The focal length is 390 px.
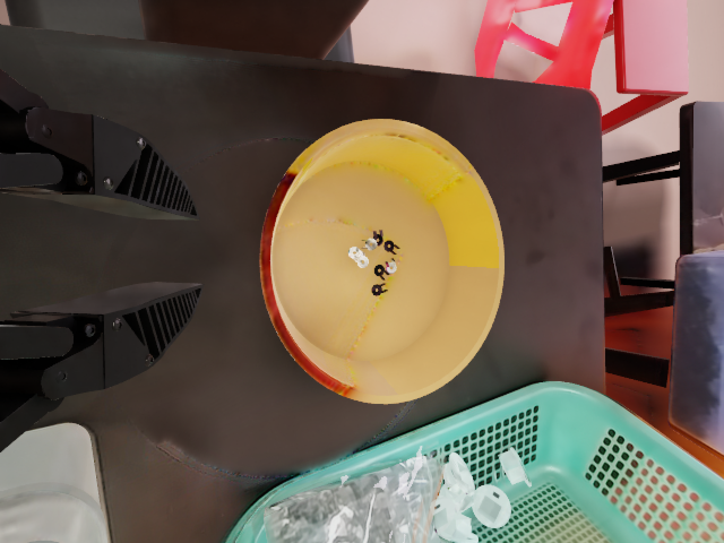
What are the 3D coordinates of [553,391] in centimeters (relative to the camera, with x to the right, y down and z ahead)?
(20.4, 12.8, 40.9)

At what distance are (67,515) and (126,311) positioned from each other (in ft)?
0.227

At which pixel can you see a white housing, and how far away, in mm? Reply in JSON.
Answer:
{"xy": [487, 505], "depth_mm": 387}

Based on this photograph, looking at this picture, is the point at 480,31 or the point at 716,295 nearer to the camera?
the point at 716,295

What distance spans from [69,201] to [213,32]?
26.6cm

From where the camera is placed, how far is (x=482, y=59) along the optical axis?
1.046 m

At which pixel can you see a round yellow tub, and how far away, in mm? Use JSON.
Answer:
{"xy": [306, 312], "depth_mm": 302}

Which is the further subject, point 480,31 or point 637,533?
point 480,31

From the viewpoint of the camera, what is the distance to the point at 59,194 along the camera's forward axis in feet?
0.359

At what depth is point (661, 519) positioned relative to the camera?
349 mm

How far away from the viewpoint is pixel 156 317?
137 millimetres

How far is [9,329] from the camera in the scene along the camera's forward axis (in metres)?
0.083

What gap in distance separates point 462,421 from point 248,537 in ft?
0.665

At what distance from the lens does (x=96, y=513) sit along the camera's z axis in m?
0.129

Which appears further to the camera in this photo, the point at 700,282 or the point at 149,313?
the point at 700,282

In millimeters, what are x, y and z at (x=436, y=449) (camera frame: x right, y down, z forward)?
(68, 162, 351)

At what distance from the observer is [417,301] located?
1.137 ft

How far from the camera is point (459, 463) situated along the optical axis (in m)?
0.354

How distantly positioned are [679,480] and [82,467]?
45.2 cm
